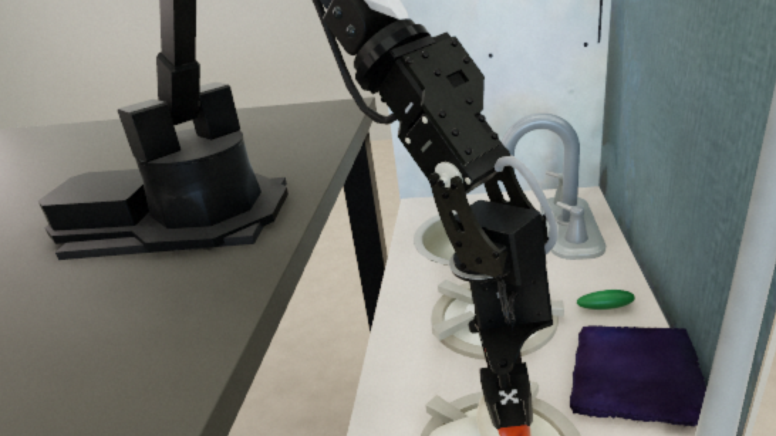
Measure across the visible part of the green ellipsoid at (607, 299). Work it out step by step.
Real size ≈ 5.5 cm
Edge pixels: (578, 299), (635, 299)
Size in pixels = 635 - 578 = 57 px
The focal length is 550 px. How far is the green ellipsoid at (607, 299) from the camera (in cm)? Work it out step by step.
Distance from the camera = focal length × real size / size in pixels = 550 × 5.5 / 57 = 53.1 cm
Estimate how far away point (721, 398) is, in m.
0.333
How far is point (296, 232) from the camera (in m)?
0.526
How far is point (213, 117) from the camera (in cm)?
53.6
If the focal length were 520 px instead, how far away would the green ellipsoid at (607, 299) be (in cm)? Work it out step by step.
Distance from the camera = focal length × real size / size in pixels = 520 × 5.5 / 57 = 50.2 cm
